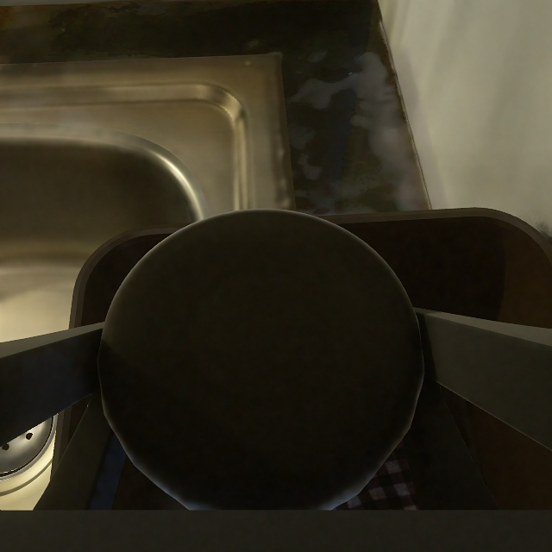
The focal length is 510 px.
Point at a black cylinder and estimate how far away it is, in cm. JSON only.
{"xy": [211, 391], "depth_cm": 7.3}
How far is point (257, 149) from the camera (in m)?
0.357
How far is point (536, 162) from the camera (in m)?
0.212
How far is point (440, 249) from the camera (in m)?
0.226
